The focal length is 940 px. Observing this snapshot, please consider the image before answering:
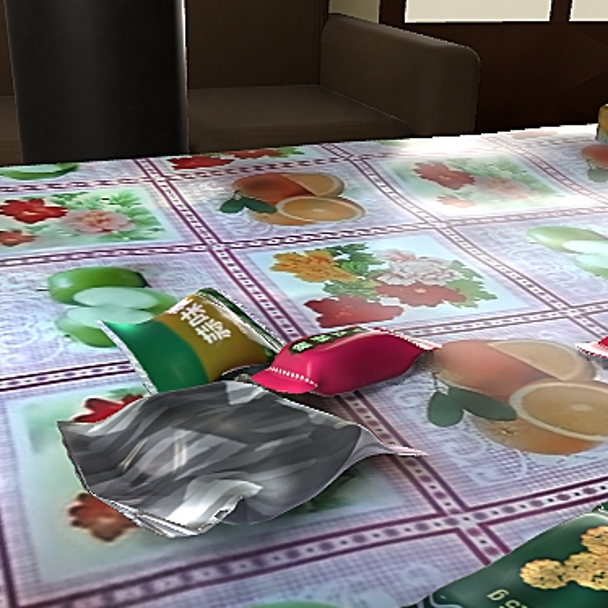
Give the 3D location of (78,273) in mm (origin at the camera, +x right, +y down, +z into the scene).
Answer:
(-101, -13, 432)

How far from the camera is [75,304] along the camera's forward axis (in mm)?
398

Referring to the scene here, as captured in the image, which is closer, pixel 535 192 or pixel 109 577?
pixel 109 577

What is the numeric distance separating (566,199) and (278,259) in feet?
0.69

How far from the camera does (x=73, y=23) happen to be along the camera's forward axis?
82.3 cm

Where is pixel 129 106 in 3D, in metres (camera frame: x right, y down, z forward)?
(-0.154, -0.174, 0.858)

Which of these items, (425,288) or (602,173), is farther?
(602,173)

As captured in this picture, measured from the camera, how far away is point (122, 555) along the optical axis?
0.24 m

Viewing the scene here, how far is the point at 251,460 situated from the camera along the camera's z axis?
0.25 metres

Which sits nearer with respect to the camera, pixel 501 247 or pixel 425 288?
pixel 425 288

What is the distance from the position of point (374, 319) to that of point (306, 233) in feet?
0.37

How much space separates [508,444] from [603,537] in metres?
0.07

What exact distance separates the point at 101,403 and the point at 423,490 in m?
0.12

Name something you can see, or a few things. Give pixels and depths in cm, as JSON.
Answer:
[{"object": "green pea snack pouch", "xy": [215, 322], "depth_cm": 33.8}, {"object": "silver foil pack", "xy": [207, 431], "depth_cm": 25.5}]

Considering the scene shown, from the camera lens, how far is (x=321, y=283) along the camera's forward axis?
1.427ft

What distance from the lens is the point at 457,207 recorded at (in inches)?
21.73

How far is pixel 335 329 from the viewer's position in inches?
15.30

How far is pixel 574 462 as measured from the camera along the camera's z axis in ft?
0.96
